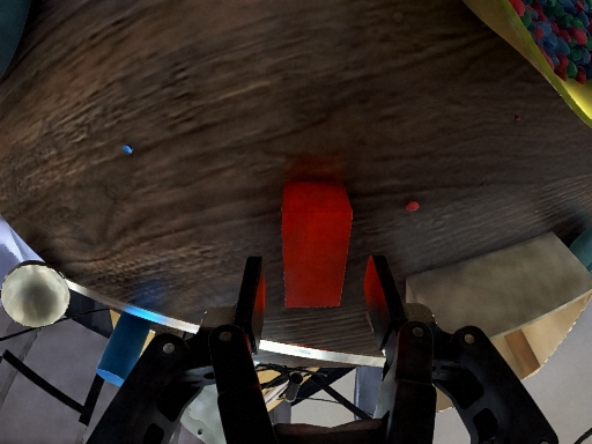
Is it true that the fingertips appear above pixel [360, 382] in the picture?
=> Yes.
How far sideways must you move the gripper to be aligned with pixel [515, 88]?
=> Right 106mm.
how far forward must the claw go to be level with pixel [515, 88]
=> 31mm.
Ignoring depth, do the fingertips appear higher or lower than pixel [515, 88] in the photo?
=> Lower.
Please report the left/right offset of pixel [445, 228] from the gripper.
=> Right 81mm.
